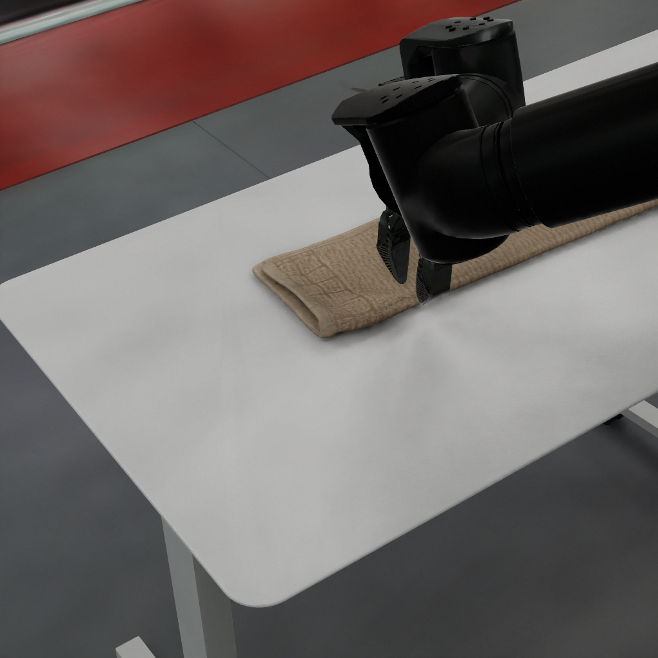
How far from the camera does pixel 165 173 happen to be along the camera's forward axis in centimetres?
324.6

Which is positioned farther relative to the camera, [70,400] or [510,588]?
[510,588]

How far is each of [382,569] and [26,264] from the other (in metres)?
1.248

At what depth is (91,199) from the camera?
3162 mm

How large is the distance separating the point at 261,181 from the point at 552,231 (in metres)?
1.748

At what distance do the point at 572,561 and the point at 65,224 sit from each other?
1541 mm

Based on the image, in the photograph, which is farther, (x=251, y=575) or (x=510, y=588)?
(x=510, y=588)

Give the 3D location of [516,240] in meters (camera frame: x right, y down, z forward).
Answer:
(0.223, -0.106, 1.512)

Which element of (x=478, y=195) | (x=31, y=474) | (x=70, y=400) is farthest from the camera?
(x=31, y=474)

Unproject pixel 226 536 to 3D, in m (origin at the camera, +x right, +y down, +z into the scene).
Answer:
(-0.095, 0.192, 1.173)

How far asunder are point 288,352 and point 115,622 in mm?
904

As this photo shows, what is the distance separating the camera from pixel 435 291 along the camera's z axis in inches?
53.28

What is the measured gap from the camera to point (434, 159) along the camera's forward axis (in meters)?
0.875

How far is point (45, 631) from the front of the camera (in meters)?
2.086

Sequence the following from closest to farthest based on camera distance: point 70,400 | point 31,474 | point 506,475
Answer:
point 506,475 < point 70,400 < point 31,474

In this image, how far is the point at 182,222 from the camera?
158.3cm

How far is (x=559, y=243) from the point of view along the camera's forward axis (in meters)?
1.509

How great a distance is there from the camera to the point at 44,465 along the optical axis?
2402mm

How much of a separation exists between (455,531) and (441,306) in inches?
34.62

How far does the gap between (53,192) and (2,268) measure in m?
0.338

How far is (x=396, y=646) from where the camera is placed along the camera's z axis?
2031mm

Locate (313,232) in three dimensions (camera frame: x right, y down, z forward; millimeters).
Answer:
(-19, -119, 1558)
